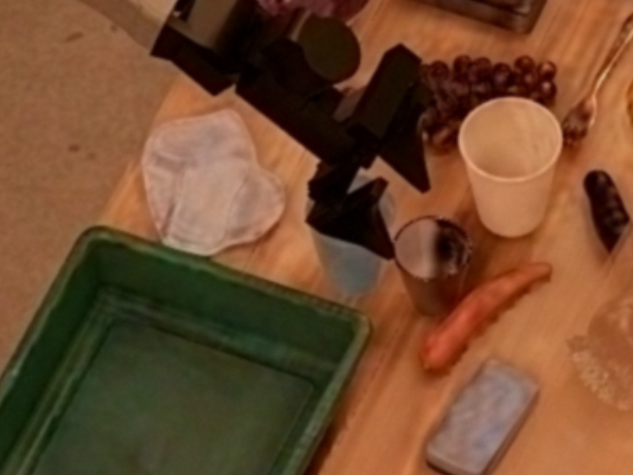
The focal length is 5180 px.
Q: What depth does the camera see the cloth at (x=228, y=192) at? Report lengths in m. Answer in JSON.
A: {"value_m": 4.65}
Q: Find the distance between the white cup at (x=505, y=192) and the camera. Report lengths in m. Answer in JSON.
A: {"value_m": 4.54}
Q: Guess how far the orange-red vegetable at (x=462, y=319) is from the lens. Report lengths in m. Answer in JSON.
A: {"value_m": 4.54}
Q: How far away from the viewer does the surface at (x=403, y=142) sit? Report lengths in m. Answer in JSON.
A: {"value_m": 4.48}
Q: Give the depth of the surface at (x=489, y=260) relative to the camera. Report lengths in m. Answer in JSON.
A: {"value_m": 4.60}
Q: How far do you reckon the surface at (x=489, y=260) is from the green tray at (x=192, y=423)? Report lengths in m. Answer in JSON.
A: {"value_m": 0.31}
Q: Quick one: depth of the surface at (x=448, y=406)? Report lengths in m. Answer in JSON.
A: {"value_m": 4.51}
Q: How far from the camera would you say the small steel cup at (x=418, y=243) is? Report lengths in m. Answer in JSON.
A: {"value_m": 4.55}
